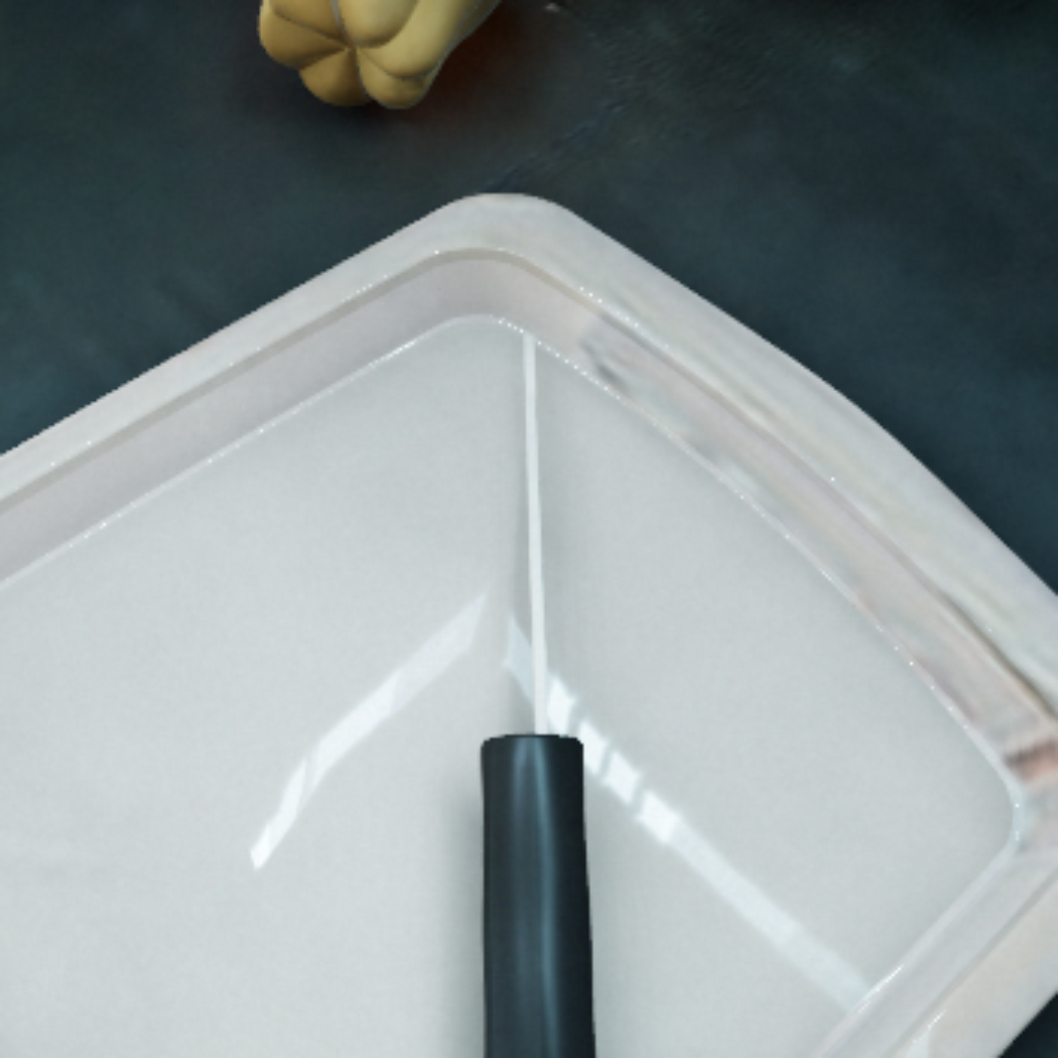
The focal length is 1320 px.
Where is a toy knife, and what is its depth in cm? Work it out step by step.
Location: (545, 1053)
Edge pixels: (481, 781), (583, 781)
Apparent size = 583 - 481 = 102 px
True size ≈ 1.2 cm
Depth = focal length * true size / apparent size = 1320 * 1.2 / 102 = 15.5 cm
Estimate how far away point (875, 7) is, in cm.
26.8
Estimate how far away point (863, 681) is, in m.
0.188
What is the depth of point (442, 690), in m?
0.186
